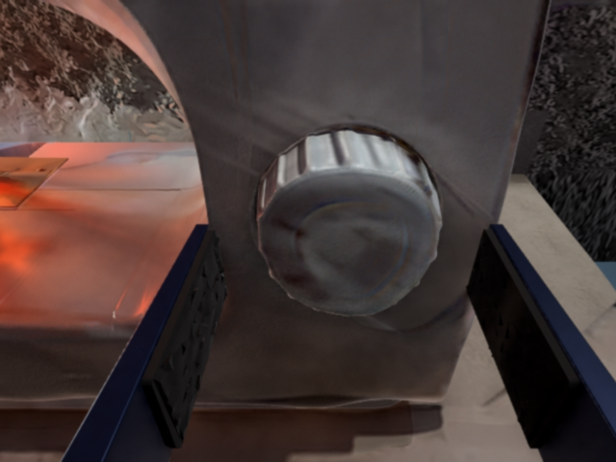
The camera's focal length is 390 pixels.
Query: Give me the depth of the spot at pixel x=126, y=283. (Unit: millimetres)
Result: Depth: 183 mm.
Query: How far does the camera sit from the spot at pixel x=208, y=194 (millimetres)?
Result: Around 133 mm.
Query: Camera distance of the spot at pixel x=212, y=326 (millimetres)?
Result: Around 112 mm.
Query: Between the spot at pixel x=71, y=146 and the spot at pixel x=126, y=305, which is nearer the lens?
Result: The spot at pixel x=126, y=305.
